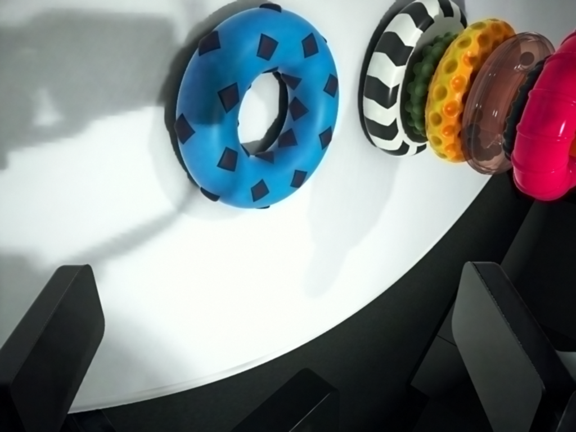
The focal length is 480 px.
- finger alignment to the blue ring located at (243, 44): 0.016 m to the left, then 0.037 m up.
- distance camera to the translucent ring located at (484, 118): 0.263 m.
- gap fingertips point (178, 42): 0.126 m.
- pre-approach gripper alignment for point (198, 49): 0.036 m to the left, then 0.035 m up.
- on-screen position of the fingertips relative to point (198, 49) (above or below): Below.
